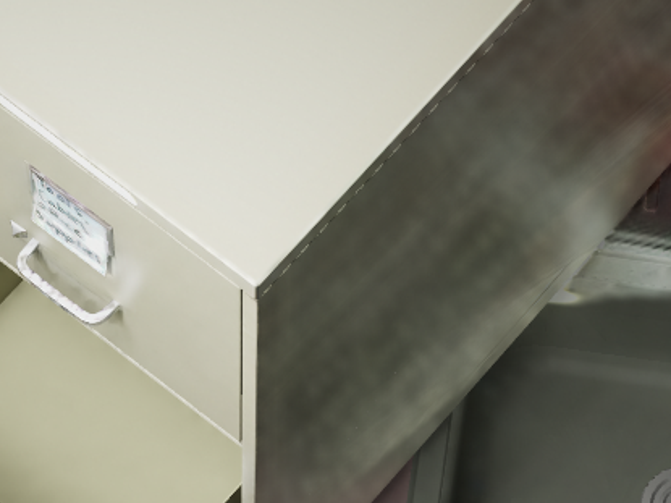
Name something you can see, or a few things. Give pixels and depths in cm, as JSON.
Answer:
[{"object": "paper note", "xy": [84, 238], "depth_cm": 315.7}]

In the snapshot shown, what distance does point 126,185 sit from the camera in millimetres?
3020

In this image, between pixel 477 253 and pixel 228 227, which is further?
pixel 477 253

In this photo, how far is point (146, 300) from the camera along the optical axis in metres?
3.180

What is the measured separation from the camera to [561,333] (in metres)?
3.965

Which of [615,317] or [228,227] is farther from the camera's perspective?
[615,317]

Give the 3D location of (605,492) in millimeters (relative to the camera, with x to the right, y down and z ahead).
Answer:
(266, 238, 3931)

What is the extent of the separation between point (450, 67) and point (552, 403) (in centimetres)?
95.5

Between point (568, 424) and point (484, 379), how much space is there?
0.095 m

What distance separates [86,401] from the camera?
3.625m

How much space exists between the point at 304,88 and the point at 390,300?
32.9 centimetres

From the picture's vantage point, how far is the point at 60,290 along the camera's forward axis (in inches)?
130.30

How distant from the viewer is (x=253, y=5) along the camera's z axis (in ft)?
10.135

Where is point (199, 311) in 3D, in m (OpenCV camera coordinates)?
(-0.106, 0.047, 3.114)

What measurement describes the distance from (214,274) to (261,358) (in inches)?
4.53

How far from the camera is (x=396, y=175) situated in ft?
10.215

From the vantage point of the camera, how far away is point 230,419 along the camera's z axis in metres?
3.259

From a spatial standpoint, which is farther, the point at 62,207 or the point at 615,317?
the point at 615,317
